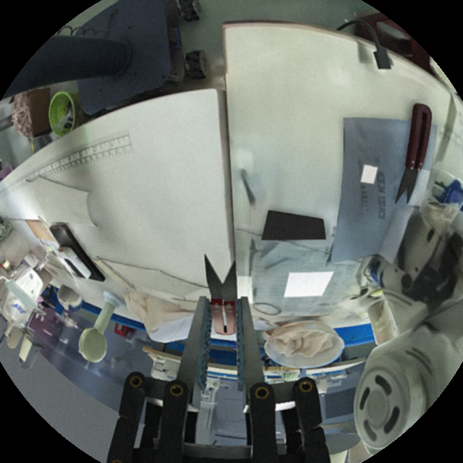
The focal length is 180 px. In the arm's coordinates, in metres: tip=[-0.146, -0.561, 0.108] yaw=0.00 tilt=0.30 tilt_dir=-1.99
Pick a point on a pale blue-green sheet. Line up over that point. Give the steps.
Pale blue-green sheet: pixel (285, 281)
Where the gripper would land: (238, 222)
Gap right in the picture ≈ 0.073 m
Gap up in the picture ≈ -0.099 m
Picture right, in the arm's axes = (cos(yaw), sin(yaw)) = (cos(0.00), sin(0.00)) = (1.000, 0.000)
Picture up, in the arm's axes = (-sin(yaw), cos(yaw)) = (0.000, 1.000)
Move = gap right · picture right + gap up · picture up = 0.073 · (1.000, 0.000) + (-0.099) · (0.000, 1.000) = (0.073, -0.099) m
Target = tip + move = (-0.146, -0.561) + (0.073, -0.099) = (-0.073, -0.660) m
Length of the move = √(0.073² + (-0.099)²) = 0.123 m
Lined up already (within 0.02 m)? 0.123 ≥ 0.02, so no
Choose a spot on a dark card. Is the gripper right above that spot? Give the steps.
Dark card: pixel (309, 226)
Where the gripper would land: (238, 222)
Gap right in the picture ≈ 0.077 m
Gap up in the picture ≈ 0.007 m, ignoring height (the point only appears below the landing spot because of the viewpoint)
Picture right, in the arm's axes = (cos(yaw), sin(yaw)) = (cos(0.00), sin(0.00)) = (1.000, 0.000)
Picture up, in the arm's axes = (-sin(yaw), cos(yaw)) = (0.000, 1.000)
Move = gap right · picture right + gap up · picture up = 0.077 · (1.000, 0.000) + 0.007 · (0.000, 1.000) = (0.077, 0.007) m
Target = tip + move = (-0.146, -0.561) + (0.077, 0.007) = (-0.069, -0.554) m
Length of the move = √(0.077² + 0.007²) = 0.077 m
Lined up (within 0.02 m)? 0.077 ≥ 0.02, so no
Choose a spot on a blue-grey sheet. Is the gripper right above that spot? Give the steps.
Blue-grey sheet: pixel (364, 205)
Where the gripper would land: (238, 222)
Gap right in the picture ≈ 0.133 m
Gap up in the picture ≈ 0.041 m
Picture right, in the arm's axes = (cos(yaw), sin(yaw)) = (cos(0.00), sin(0.00)) = (1.000, 0.000)
Picture up, in the arm's axes = (-sin(yaw), cos(yaw)) = (0.000, 1.000)
Move = gap right · picture right + gap up · picture up = 0.133 · (1.000, 0.000) + 0.041 · (0.000, 1.000) = (0.133, 0.041) m
Target = tip + move = (-0.146, -0.561) + (0.133, 0.041) = (-0.013, -0.520) m
Length of the move = √(0.133² + 0.041²) = 0.139 m
Lined up (within 0.02 m)? 0.139 ≥ 0.02, so no
